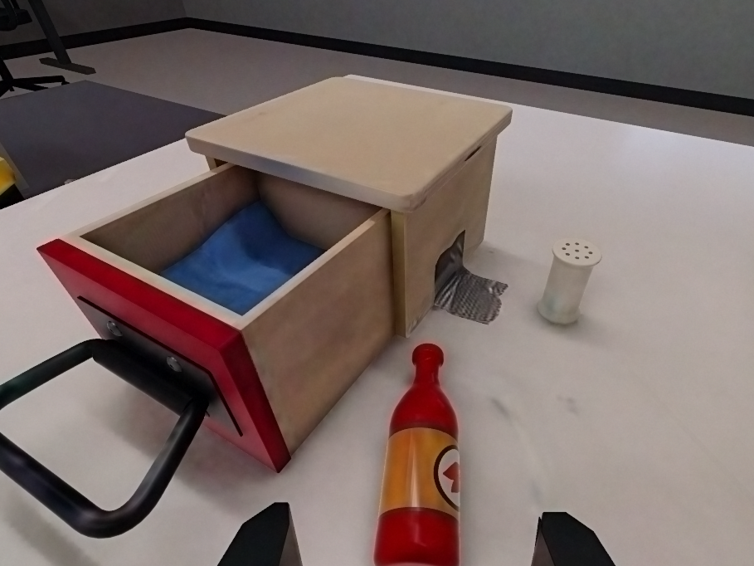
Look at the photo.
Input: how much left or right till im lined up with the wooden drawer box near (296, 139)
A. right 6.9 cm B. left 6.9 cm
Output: B
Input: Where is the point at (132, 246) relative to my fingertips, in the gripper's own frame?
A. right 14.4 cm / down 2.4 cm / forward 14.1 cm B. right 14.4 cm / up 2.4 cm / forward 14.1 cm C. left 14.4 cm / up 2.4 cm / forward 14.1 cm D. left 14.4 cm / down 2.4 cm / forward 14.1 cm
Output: C
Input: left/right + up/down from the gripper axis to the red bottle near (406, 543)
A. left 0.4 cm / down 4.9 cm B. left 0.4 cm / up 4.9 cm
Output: A
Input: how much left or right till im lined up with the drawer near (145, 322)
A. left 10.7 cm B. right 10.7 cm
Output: A
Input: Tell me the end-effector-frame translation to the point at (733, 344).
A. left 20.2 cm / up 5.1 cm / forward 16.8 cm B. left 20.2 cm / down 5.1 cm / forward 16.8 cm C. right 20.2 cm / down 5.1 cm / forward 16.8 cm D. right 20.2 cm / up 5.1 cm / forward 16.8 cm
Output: C
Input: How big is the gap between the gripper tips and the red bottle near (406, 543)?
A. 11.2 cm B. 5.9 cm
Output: B
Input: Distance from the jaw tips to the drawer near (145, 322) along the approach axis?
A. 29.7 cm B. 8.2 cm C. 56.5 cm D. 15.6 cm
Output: B
